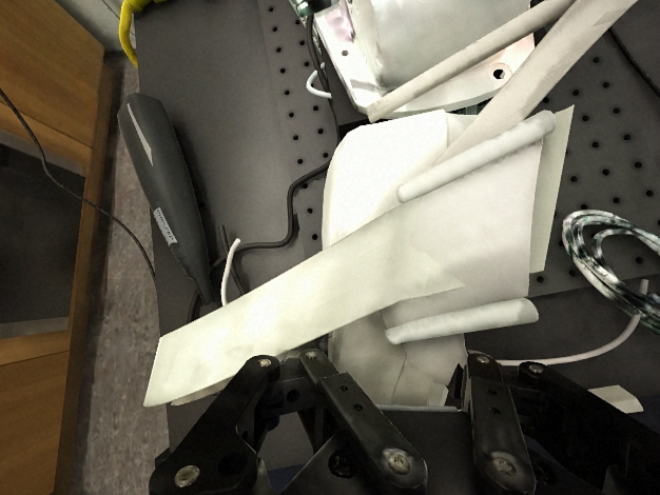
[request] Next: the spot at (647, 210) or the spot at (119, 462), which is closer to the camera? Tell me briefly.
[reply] The nearer one is the spot at (647, 210).
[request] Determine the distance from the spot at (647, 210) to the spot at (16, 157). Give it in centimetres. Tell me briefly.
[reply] I get 135.3 cm.
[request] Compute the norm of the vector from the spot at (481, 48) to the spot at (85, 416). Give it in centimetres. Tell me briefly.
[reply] About 156.4 cm.
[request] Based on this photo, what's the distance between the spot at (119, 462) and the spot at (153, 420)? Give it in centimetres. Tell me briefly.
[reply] They're about 19.5 cm apart.
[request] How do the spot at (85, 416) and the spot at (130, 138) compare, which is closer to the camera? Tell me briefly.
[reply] Going with the spot at (130, 138).
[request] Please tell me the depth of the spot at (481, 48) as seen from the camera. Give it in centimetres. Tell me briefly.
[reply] It's about 13.3 cm away.
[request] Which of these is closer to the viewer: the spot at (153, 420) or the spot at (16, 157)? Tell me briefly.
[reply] The nearer one is the spot at (16, 157).
